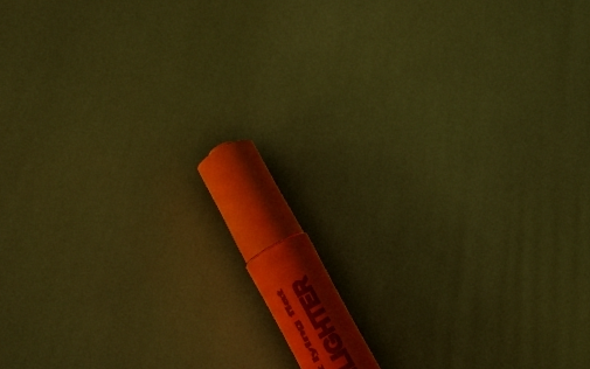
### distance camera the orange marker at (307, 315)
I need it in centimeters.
It's about 13.6 centimeters away.

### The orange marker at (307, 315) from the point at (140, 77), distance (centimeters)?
About 8.1 centimeters apart.

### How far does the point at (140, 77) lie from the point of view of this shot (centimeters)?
About 16.7 centimeters.

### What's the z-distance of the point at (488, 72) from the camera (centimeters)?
About 17.5 centimeters.

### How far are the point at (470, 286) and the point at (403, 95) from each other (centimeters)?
They're about 5.7 centimeters apart.

